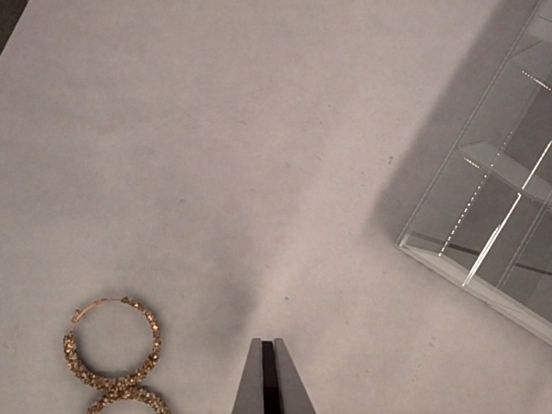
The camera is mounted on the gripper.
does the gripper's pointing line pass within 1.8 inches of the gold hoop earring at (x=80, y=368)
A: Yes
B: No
B: No

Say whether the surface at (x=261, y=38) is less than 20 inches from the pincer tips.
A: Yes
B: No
A: Yes

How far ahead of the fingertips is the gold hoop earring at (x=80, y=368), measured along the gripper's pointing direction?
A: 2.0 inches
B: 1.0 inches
B: 1.0 inches

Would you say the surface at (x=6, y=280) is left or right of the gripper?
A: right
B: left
B: left

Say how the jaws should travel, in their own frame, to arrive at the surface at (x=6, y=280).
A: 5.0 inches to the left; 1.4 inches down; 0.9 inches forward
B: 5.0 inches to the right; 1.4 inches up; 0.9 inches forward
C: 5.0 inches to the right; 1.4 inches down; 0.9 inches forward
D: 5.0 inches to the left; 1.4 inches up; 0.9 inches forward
D: 5.0 inches to the left; 1.4 inches up; 0.9 inches forward

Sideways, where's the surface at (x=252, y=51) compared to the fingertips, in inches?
0.3 inches to the left

